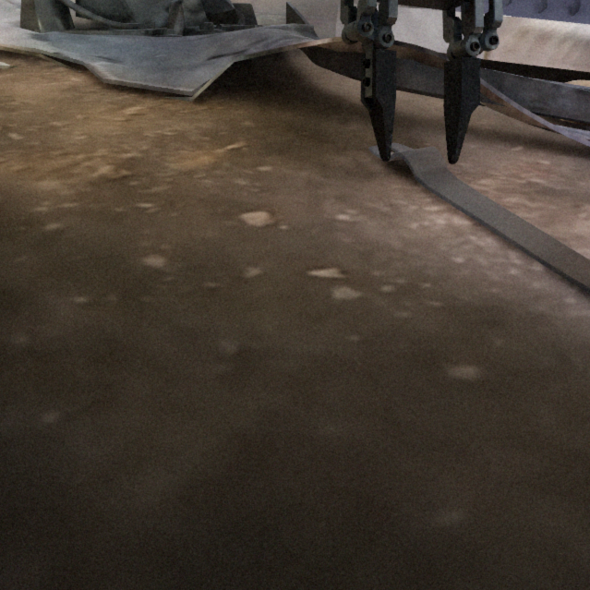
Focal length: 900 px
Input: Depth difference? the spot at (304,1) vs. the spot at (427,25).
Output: Around 19 centimetres
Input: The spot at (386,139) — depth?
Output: Around 50 centimetres
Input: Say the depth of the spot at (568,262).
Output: Around 41 centimetres
